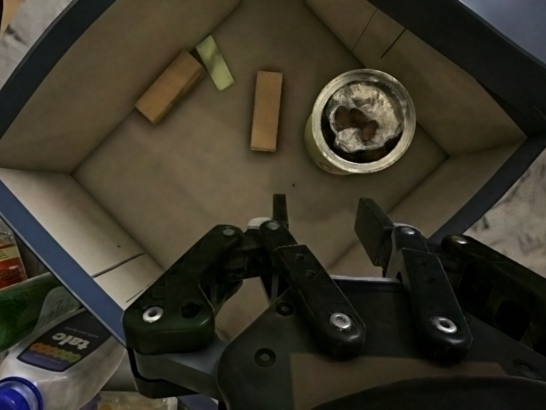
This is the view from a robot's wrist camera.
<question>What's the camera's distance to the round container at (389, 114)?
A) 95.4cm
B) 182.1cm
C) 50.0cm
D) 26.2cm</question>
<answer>D) 26.2cm</answer>
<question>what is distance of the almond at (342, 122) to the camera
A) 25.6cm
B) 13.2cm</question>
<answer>A) 25.6cm</answer>
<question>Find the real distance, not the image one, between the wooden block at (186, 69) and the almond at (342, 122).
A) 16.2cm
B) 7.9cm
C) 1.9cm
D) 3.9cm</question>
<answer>A) 16.2cm</answer>
